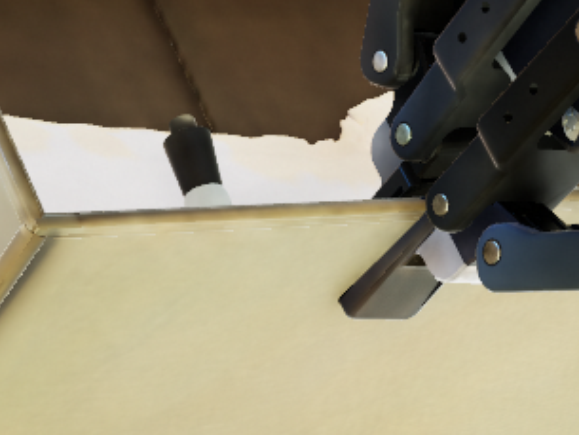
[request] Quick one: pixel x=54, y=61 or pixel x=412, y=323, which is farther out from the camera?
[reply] pixel x=54, y=61
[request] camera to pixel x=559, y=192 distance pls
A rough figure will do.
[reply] ~45 centimetres
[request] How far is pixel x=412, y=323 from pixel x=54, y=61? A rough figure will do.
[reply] ~35 centimetres
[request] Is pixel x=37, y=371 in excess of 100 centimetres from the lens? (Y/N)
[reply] N
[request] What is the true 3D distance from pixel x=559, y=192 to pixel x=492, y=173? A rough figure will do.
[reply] ~2 centimetres
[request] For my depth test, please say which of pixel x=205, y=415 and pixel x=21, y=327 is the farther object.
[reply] pixel x=205, y=415
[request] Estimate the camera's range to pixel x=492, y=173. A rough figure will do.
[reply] ~43 centimetres
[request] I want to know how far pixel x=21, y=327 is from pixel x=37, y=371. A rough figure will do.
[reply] ~2 centimetres
